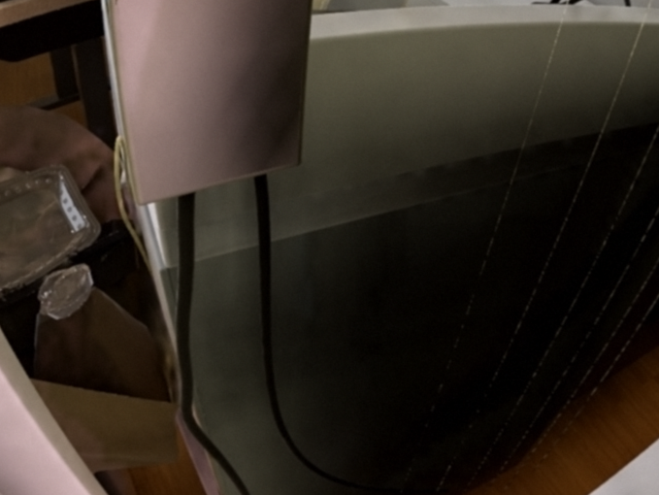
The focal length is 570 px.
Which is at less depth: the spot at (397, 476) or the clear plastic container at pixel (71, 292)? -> the clear plastic container at pixel (71, 292)
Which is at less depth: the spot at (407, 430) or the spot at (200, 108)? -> the spot at (200, 108)
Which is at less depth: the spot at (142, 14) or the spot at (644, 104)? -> the spot at (142, 14)
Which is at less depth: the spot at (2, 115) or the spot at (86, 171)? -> the spot at (2, 115)
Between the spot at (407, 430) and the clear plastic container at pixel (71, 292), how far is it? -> 43.8 centimetres
